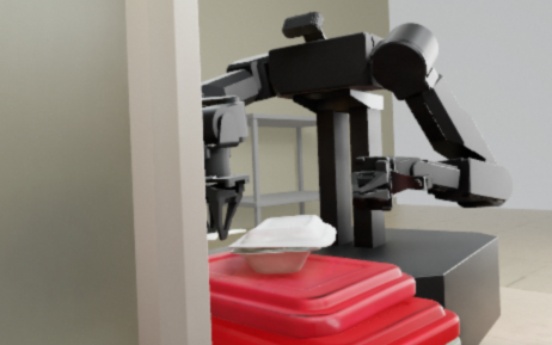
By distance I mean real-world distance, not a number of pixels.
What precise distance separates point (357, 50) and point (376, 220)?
424mm

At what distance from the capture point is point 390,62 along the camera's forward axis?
1.06 meters

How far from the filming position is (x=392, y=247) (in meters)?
1.24

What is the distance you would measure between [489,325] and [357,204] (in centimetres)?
55.3

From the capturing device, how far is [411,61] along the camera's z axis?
40.93 inches

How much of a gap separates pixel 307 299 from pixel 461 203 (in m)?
0.77

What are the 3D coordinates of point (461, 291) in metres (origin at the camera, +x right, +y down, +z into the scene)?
(0.381, 0.245, 1.046)

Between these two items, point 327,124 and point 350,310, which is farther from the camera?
point 327,124

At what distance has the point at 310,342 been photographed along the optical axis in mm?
538

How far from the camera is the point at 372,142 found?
1257 millimetres

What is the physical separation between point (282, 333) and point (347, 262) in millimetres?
214

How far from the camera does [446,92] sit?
110.4 cm

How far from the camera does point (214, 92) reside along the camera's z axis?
114.3 centimetres

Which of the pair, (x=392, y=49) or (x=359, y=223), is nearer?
(x=392, y=49)

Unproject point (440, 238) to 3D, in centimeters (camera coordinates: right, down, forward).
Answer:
(43.7, 17.5, 135.5)

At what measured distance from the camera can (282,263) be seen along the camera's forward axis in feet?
2.20
